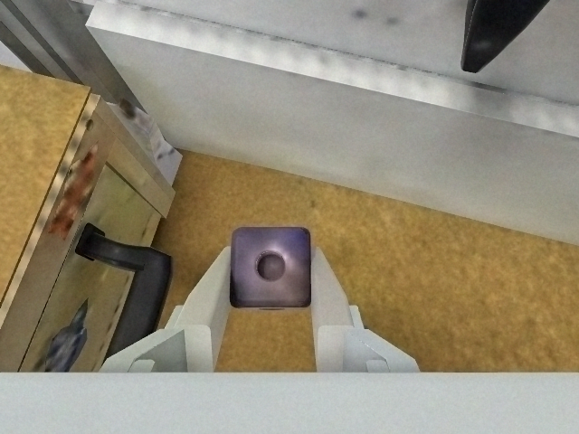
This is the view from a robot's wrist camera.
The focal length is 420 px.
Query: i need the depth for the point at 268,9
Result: 0.285 m
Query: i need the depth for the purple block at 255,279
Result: 0.175 m
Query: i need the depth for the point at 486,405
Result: 0.090 m
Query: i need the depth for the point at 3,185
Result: 0.305 m
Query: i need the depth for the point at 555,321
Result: 0.488 m
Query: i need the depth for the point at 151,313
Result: 0.348 m
